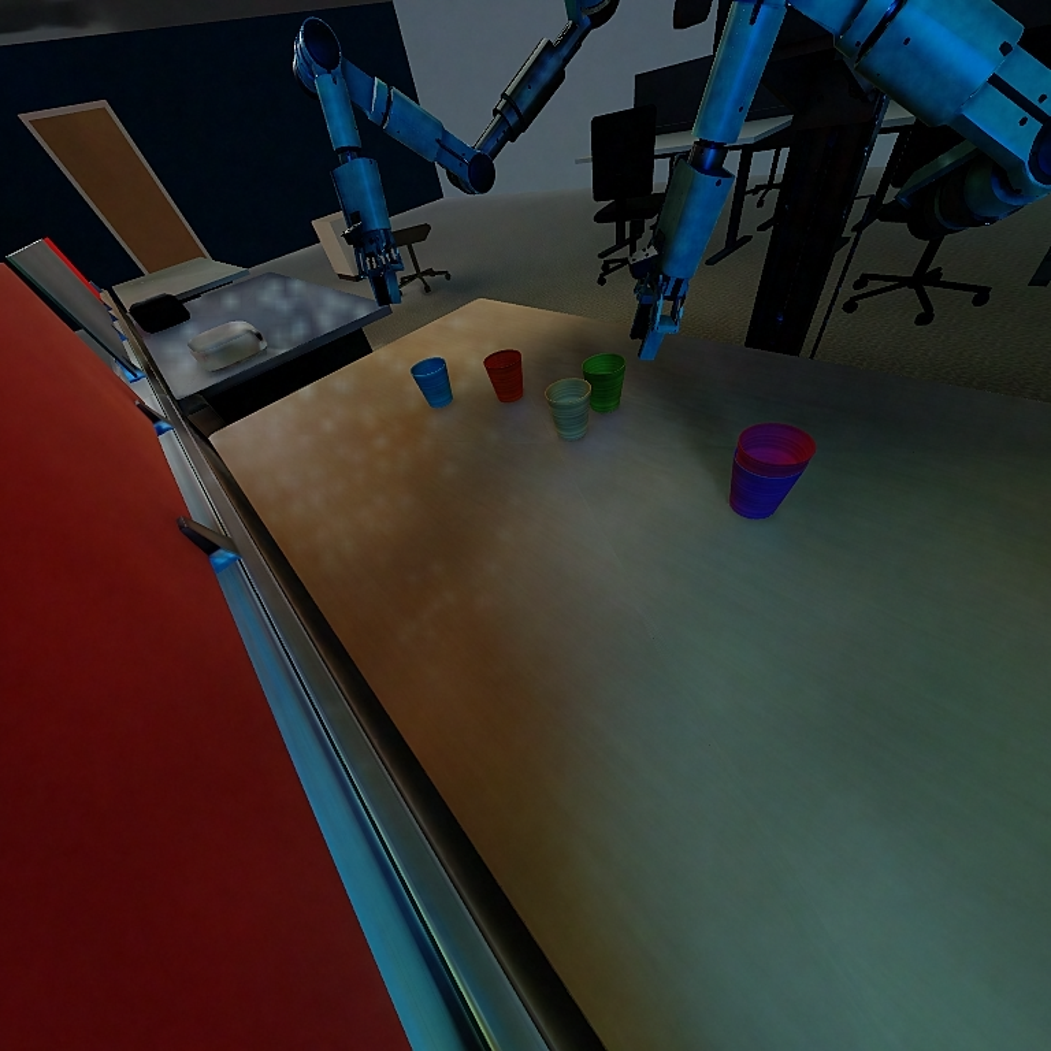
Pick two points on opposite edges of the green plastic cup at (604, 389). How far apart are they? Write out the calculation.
True span ≈ 10.7 cm
Edge pixels: (604, 353), (604, 412)
Span in pixels = 412 - 353 = 59 px
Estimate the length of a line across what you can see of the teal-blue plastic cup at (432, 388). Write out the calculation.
True span ≈ 10.6 cm
Edge pixels: (426, 358), (436, 407)
Span in pixels = √((436 - 426)² + (407 - 358)²) = 50 px
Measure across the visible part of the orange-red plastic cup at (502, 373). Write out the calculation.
True span ≈ 10.6 cm
Edge pixels: (501, 350), (505, 402)
Span in pixels = √((505 - 501)² + (402 - 350)²) = 52 px
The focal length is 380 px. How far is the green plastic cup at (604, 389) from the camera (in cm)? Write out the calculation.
Depth = focal length · true span / span in pixels = 380 · 10.7 / 59 = 68.9 cm
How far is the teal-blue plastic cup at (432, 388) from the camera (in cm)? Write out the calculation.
Depth = focal length · true span / span in pixels = 380 · 10.6 / 50 = 80.6 cm
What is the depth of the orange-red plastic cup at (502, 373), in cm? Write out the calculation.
Depth = focal length · true span / span in pixels = 380 · 10.6 / 52 = 77.5 cm
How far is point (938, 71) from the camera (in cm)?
32.1
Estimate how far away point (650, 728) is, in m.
0.36
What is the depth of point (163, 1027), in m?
0.13
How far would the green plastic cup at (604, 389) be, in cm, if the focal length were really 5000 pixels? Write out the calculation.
Depth = focal length · true span / span in pixels = 5000 · 10.7 / 59 = 906.8 cm
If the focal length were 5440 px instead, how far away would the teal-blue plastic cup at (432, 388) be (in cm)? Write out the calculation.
Depth = focal length · true span / span in pixels = 5440 · 10.6 / 50 = 1153.3 cm
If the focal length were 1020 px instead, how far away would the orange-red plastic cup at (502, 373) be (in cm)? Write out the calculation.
Depth = focal length · true span / span in pixels = 1020 · 10.6 / 52 = 207.9 cm
